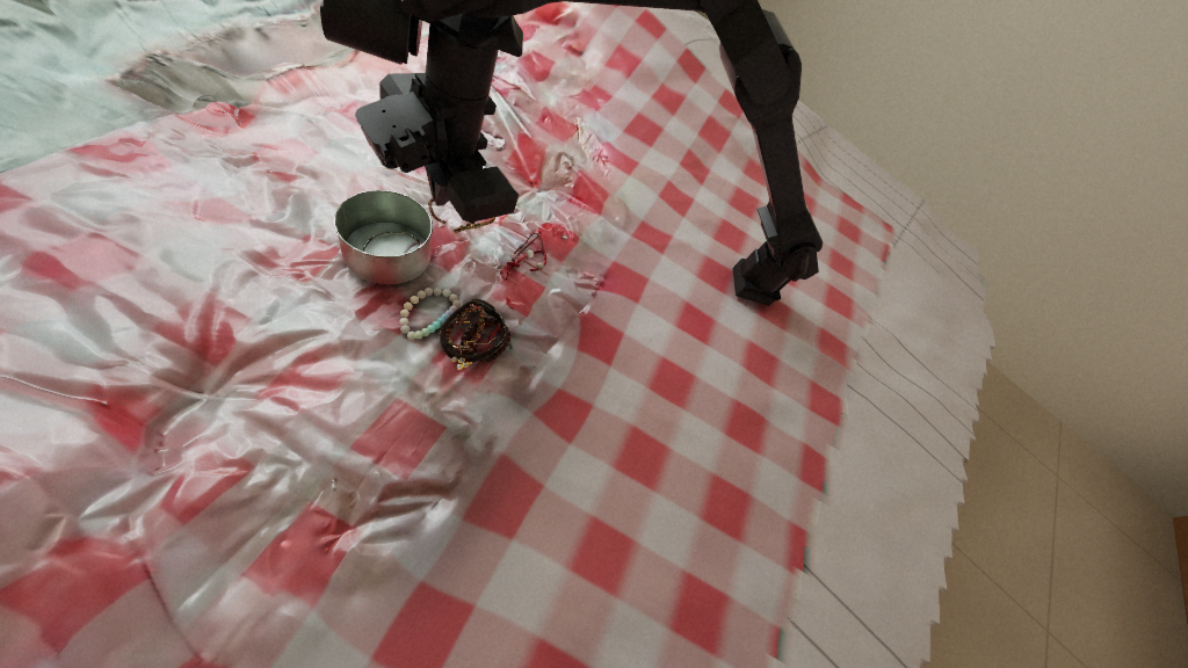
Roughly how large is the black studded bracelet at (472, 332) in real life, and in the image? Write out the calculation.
Actual span ~ 7.9 cm
Opposite edges: (445, 353), (499, 313)
Span in the image = sqrt((499 - 445)**2 + (353 - 313)**2) = 67 px
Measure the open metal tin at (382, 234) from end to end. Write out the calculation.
Actual span ~ 11.2 cm
Opposite edges: (382, 190), (382, 284)
Span in the image = 284 - 190 = 94 px
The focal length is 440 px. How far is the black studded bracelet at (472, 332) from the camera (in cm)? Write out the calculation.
Depth = focal length * actual span / span in the image = 440 * 7.9 / 67 = 51.9 cm
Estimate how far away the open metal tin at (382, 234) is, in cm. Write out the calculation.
Depth = focal length * actual span / span in the image = 440 * 11.2 / 94 = 52.4 cm
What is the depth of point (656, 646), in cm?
41.4
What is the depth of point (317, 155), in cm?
58.0
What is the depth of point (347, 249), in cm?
48.0
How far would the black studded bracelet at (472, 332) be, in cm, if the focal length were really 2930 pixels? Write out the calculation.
Depth = focal length * actual span / span in the image = 2930 * 7.9 / 67 = 345.5 cm
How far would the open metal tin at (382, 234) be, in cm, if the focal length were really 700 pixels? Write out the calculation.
Depth = focal length * actual span / span in the image = 700 * 11.2 / 94 = 83.4 cm
